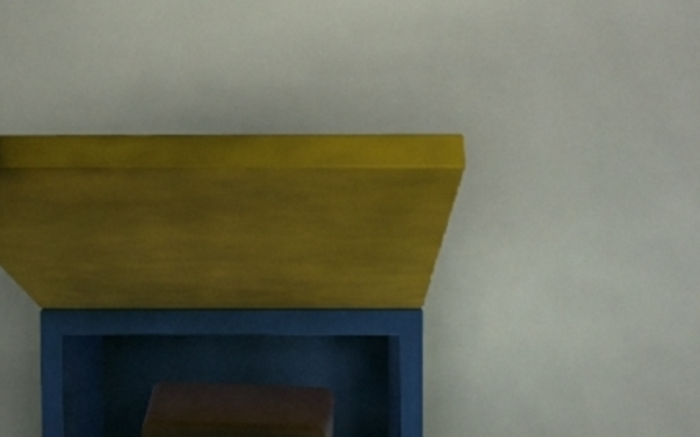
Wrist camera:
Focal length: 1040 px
Of the spot at pixel column 561, row 71 and the spot at pixel column 90, row 256, the lower depth value goes to the spot at pixel column 90, row 256.
From the viewpoint of this photo, the spot at pixel column 260, row 356 is 14cm away.
The spot at pixel column 564, row 245 appears at a camera distance of 14cm.
From the lens, the spot at pixel column 669, row 115 is about 14cm away.
The distance from the camera to the spot at pixel column 642, row 5 is 14cm.
The spot at pixel column 578, row 119 appears at a camera distance of 14cm.
The real-world distance between the spot at pixel column 564, row 245 and the spot at pixel column 669, row 115 is approximately 2cm.
